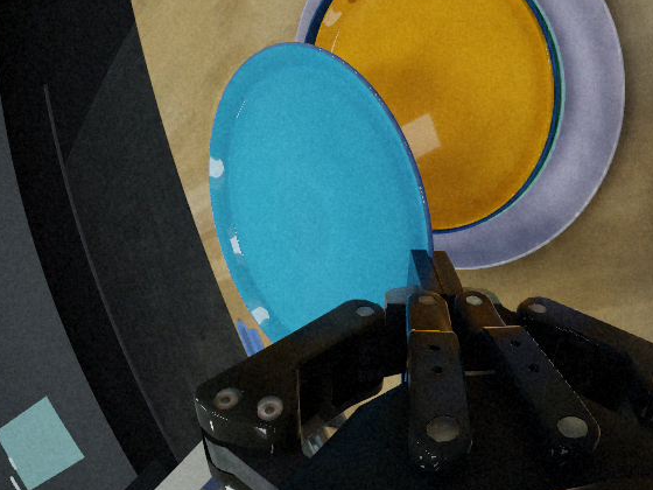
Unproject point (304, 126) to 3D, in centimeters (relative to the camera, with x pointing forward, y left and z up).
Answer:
(20.7, 1.1, 5.6)

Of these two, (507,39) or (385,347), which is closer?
(385,347)

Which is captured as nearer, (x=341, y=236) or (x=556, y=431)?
(x=556, y=431)

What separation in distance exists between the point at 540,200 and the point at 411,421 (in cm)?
21.6

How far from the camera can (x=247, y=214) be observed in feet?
0.888

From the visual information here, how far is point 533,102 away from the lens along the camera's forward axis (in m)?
0.209

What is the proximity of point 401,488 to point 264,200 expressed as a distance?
201 mm

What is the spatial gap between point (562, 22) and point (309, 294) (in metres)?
0.210

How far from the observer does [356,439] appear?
0.263 feet

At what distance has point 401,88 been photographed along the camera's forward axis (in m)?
0.267

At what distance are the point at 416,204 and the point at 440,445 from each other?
0.366ft

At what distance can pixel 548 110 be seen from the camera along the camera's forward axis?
0.198 metres

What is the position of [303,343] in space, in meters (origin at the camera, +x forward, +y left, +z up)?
(0.106, 0.006, -0.024)

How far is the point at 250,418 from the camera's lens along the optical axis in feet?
0.271

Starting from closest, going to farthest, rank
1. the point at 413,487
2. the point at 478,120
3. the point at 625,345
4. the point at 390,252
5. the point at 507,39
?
1. the point at 413,487
2. the point at 625,345
3. the point at 390,252
4. the point at 507,39
5. the point at 478,120

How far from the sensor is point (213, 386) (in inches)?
3.57

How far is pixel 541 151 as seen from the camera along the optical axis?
0.207 metres

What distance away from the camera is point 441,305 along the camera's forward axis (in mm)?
121

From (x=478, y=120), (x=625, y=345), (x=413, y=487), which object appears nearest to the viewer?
(x=413, y=487)

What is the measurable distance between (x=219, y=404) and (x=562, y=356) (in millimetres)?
97

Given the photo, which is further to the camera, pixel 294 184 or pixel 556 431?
pixel 294 184

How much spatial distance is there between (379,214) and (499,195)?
0.307 feet

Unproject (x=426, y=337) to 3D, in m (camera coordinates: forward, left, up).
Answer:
(0.099, -0.023, -0.022)
